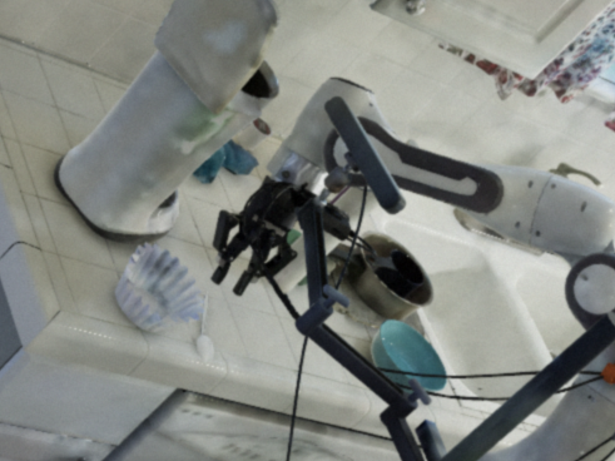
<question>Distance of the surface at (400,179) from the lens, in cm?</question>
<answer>Roughly 286 cm from the viewpoint.</answer>
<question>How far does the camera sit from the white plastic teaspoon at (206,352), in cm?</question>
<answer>About 298 cm.</answer>
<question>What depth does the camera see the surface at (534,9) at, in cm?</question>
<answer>Around 311 cm.</answer>
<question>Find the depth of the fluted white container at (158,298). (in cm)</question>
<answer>The depth is 299 cm.</answer>
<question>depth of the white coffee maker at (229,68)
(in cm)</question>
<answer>Looks like 276 cm.</answer>
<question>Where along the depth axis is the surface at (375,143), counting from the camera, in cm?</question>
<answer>The surface at (375,143) sits about 286 cm away.</answer>
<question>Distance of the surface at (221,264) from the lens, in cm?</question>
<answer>The depth is 301 cm.</answer>
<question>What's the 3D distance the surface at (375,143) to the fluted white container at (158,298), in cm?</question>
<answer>About 41 cm apart.</answer>
